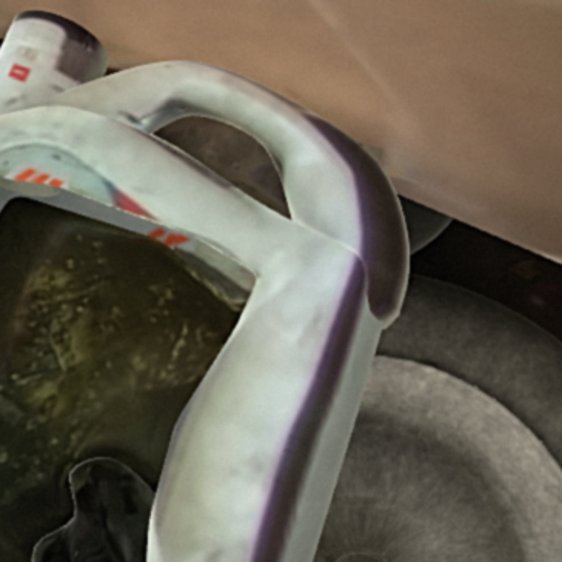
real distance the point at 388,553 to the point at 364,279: 18 in
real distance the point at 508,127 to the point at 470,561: 16 in
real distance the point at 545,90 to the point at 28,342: 11 in
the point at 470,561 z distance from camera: 29 in
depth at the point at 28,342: 16 in
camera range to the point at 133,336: 16 in
